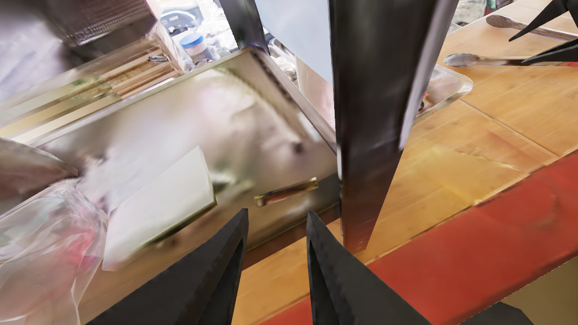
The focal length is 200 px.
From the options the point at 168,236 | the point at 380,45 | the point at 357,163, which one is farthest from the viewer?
the point at 168,236

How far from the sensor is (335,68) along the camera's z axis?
6.3cm

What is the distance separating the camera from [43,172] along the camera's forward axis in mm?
186

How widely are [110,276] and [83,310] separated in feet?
0.072

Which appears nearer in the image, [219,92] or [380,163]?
[380,163]

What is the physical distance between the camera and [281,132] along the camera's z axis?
20.0 centimetres

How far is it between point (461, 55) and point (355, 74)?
23.48 inches

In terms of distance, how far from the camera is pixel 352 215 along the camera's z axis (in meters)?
0.172

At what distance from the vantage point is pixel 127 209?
0.550 feet

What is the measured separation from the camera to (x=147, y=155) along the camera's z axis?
226mm

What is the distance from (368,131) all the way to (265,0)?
0.694 ft

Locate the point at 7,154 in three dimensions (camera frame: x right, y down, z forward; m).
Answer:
(-0.241, -0.007, 0.174)

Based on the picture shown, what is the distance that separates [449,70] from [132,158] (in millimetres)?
576

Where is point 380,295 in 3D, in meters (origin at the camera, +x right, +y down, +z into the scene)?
(0.023, 0.034, 0.051)

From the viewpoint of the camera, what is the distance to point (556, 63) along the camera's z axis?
0.428 meters

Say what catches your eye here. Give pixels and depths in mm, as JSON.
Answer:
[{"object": "jar", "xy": [200, 47], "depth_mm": 986}, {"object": "short narrow rod", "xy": [267, 199], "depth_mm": 154}]

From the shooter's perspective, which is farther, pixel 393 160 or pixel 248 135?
pixel 248 135

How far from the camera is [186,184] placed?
0.171 metres
